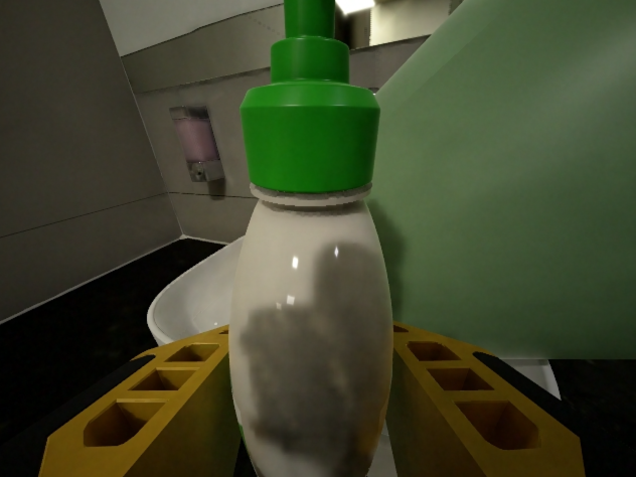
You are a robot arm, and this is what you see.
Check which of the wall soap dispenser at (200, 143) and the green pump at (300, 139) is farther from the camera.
the wall soap dispenser
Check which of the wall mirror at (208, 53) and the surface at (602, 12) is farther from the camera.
the wall mirror at (208, 53)
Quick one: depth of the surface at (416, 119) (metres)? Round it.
approx. 0.13 m
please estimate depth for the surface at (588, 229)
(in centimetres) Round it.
approx. 9 cm
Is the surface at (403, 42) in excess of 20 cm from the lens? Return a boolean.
true
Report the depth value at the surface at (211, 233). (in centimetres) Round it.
approx. 73 cm
